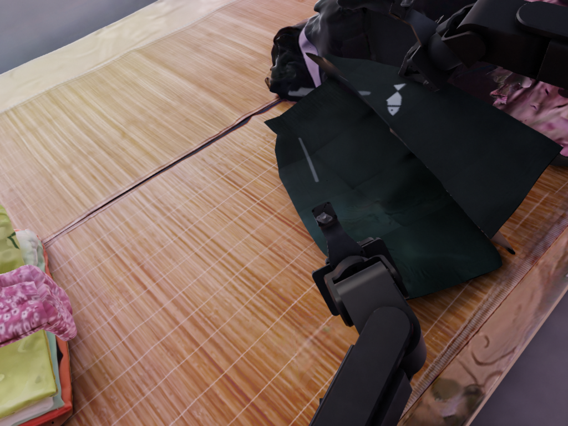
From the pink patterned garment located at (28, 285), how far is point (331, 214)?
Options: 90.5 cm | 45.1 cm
45.1 cm
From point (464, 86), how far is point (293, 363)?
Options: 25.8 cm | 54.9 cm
54.9 cm
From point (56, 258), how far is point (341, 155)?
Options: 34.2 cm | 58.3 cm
58.3 cm
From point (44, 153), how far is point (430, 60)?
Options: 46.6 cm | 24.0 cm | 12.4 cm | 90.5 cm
90.5 cm
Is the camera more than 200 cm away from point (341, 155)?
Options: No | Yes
No
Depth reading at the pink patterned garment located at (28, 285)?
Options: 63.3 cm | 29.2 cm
63.3 cm
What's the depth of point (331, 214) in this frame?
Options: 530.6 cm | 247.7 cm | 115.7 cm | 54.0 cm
54.0 cm
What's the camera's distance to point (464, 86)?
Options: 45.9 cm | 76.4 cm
76.4 cm
